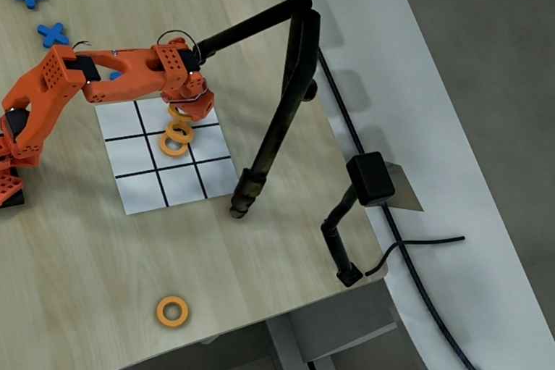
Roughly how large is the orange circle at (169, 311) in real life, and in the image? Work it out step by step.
Real size ≈ 4.3 cm
Endpoints: (156, 311), (188, 311)
Apparent size = 188 − 156 = 32 px
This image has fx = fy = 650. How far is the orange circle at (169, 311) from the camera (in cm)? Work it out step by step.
Distance from the camera = focal length × real size ÷ apparent size = 650 × 4.3 ÷ 32 = 87.3 cm
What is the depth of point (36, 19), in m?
0.999
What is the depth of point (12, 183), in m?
0.867
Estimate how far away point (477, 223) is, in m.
1.258
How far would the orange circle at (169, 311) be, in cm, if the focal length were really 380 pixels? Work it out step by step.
Distance from the camera = focal length × real size ÷ apparent size = 380 × 4.3 ÷ 32 = 51.1 cm
